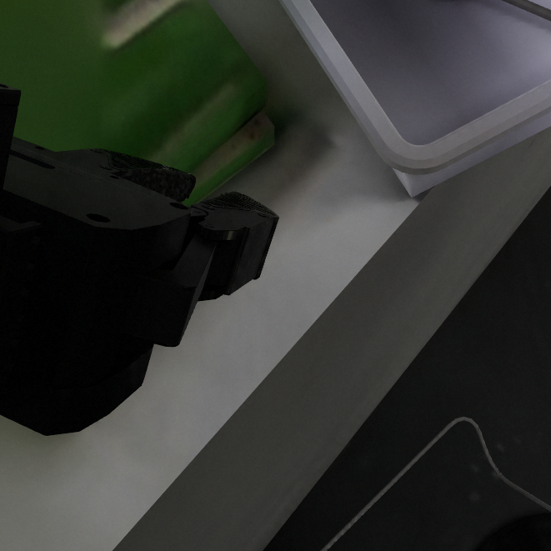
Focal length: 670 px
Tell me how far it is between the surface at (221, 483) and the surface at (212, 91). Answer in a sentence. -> Measured point to point, the surface at (221, 483) and the surface at (212, 91) are 23.8 cm apart.
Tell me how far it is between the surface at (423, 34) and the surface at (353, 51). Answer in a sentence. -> Measured point to point, the surface at (423, 34) and the surface at (353, 51) are 4.5 cm apart.
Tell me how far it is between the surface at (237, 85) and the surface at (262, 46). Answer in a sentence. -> Measured point to point, the surface at (237, 85) and the surface at (262, 46) are 7.8 cm apart.
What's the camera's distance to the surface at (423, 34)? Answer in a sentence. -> Relative to the camera, the surface at (423, 34) sits at a depth of 41.5 cm.
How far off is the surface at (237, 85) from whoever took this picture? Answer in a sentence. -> The z-distance from the camera to the surface at (237, 85) is 36.7 cm.
